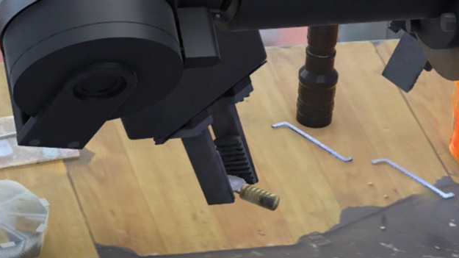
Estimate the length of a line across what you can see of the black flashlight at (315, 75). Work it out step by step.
True size ≈ 3.3 cm
Edge pixels: (298, 74), (338, 77)
Size in pixels = √((338 - 298)² + (77 - 74)²) = 40 px
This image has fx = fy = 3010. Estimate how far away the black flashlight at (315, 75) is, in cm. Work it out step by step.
Distance = focal length · true size / size in pixels = 3010 · 3.3 / 40 = 248.3 cm
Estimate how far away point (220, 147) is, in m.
2.245
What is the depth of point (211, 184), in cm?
222.4
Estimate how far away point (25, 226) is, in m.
2.282
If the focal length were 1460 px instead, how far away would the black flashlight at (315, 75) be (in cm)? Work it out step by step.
Distance = focal length · true size / size in pixels = 1460 · 3.3 / 40 = 120.5 cm
